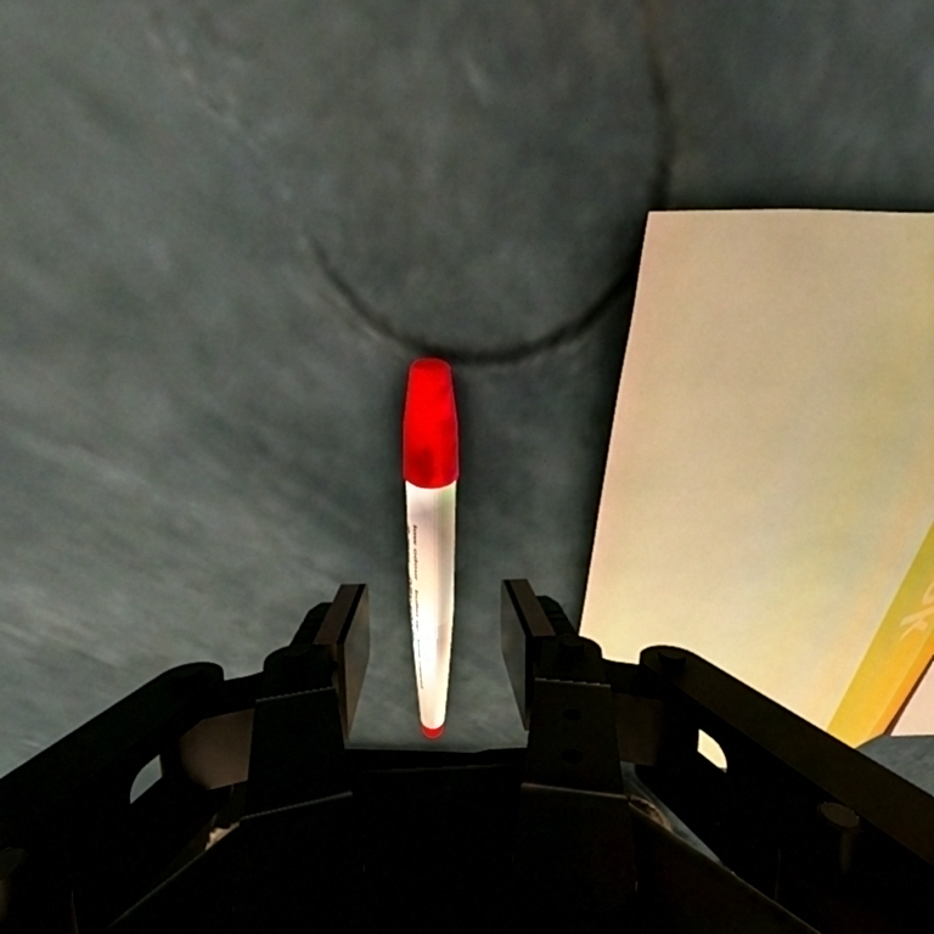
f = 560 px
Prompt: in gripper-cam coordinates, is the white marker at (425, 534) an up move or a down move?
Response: Up

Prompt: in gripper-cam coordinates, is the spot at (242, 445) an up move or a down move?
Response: Up

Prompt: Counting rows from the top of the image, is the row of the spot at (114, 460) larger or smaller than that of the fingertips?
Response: Smaller

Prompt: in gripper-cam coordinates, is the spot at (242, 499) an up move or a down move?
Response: Up

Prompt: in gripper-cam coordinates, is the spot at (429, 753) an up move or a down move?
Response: Down

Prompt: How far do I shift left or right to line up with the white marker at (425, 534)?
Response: 0.3 centimetres to the left

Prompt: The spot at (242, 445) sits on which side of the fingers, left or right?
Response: Left

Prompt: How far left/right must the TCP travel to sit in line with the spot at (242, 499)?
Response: 5.6 centimetres to the left

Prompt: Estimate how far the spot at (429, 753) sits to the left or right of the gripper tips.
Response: 0.3 centimetres to the left

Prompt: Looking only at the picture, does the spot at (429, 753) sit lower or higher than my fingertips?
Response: Lower

